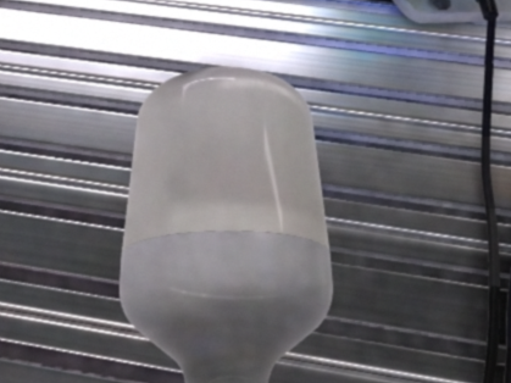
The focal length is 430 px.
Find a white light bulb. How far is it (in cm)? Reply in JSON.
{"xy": [203, 229], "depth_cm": 16.3}
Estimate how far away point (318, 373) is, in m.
0.229
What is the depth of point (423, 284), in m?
0.248
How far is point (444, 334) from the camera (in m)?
0.237
